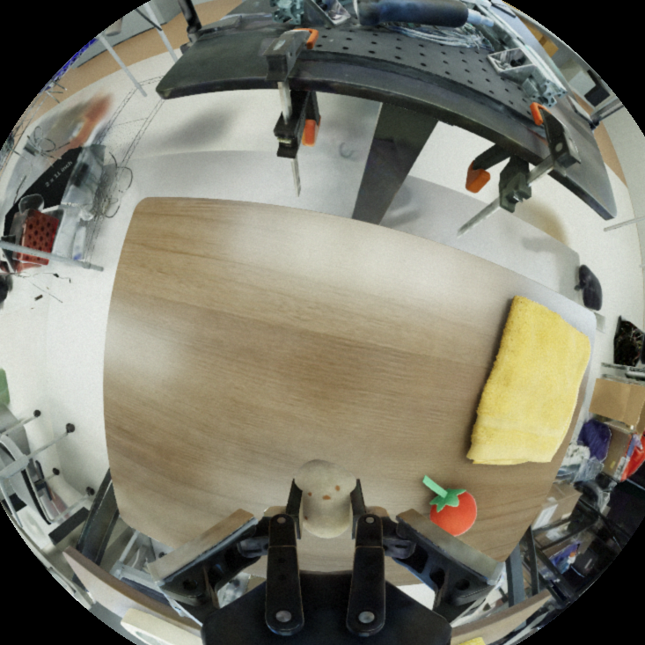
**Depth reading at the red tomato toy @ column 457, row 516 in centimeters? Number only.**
17.2

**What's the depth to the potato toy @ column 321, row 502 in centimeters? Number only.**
11.8

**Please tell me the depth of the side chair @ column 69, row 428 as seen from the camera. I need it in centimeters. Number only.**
87.9

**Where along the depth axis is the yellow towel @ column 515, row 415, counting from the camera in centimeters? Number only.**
19.2

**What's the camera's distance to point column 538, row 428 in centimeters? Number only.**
19.5

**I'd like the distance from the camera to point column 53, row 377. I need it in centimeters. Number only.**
92.6

